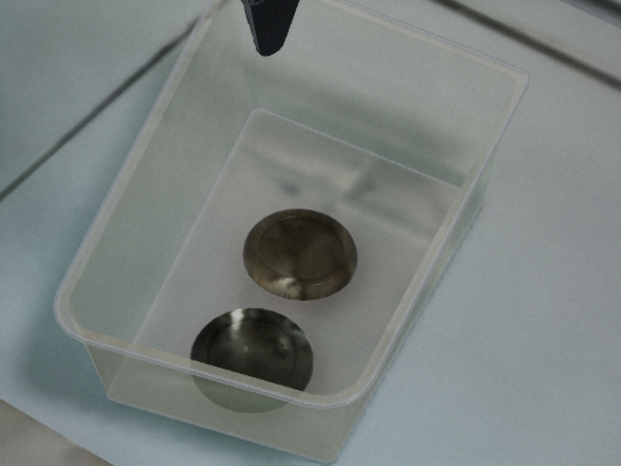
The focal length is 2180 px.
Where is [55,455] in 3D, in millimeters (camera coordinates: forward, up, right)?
(626, -64, -73)

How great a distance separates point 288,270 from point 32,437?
191mm

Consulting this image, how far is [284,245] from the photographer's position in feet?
2.65

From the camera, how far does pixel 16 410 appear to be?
63.8cm

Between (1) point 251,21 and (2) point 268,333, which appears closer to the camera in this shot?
(1) point 251,21

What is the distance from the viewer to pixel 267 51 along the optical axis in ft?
2.17

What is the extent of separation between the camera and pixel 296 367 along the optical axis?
0.77 m

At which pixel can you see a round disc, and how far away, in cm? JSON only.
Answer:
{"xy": [324, 260], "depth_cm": 80.5}

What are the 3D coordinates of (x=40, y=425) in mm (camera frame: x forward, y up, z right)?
(634, -56, -78)

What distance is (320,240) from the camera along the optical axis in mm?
811

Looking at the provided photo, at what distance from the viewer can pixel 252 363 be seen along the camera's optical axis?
2.531 feet

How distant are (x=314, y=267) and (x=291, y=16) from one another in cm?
16.9

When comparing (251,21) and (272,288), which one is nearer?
(251,21)

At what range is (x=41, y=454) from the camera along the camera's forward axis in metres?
0.63

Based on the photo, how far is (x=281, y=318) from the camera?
2.575 ft
